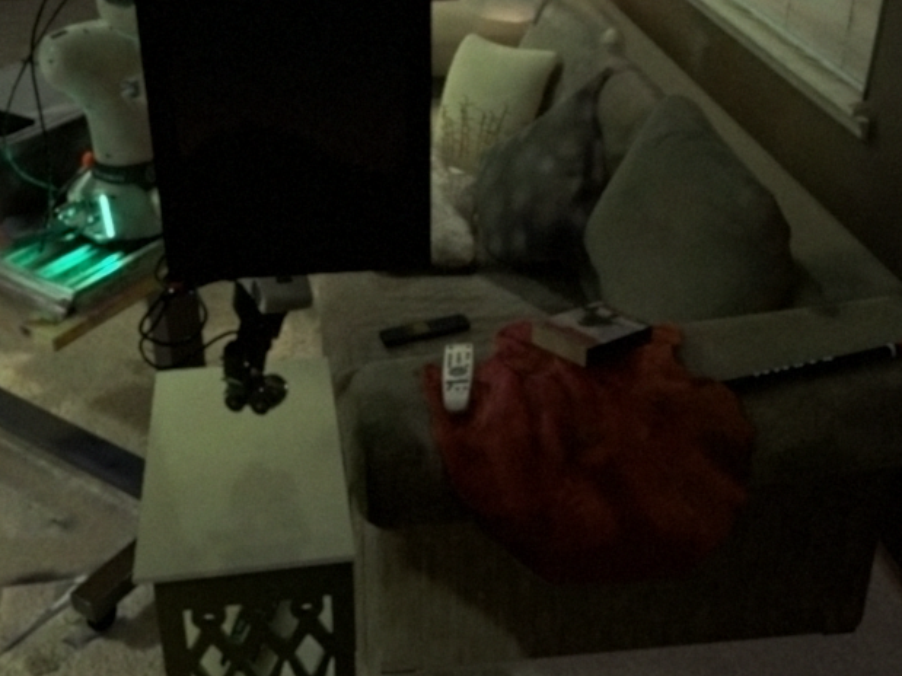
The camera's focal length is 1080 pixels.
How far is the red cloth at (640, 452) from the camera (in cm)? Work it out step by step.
Physical span ≈ 47.3 cm
Edge pixels: (442, 452), (751, 452)
Apparent span = 751 − 442 = 309 px
Distance = focal length × physical span / apparent span = 1080 × 47.3 / 309 = 165.3 cm
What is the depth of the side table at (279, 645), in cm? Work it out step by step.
Physical span ≈ 23.9 cm
Edge pixels: (163, 661), (355, 635)
Apparent span = √((355 − 163)² + (661 − 635)²) = 194 px
Distance = focal length × physical span / apparent span = 1080 × 23.9 / 194 = 133.1 cm
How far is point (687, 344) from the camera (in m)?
1.756
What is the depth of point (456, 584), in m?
1.909
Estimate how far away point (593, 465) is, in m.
1.544
